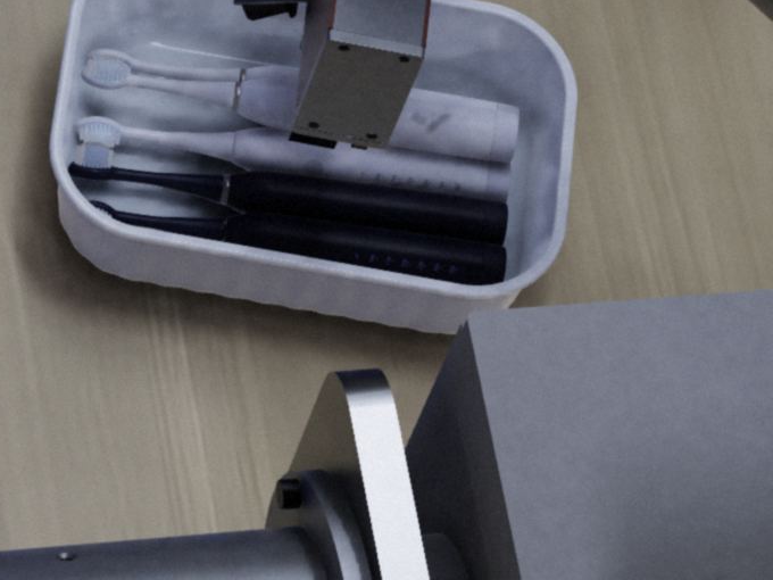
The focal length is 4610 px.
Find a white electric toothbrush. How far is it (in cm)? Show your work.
Position in the image: (435, 132)
Opposite edges: (450, 154), (457, 104)
Span in pixels = √((457 − 450)² + (154 − 104)²) = 50 px
Real span ≈ 2.4 cm
Distance = focal length × real span ÷ span in pixels = 4610 × 2.4 ÷ 50 = 221.3 cm
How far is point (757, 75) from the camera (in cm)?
229.3
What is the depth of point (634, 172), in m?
2.255
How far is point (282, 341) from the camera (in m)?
2.181
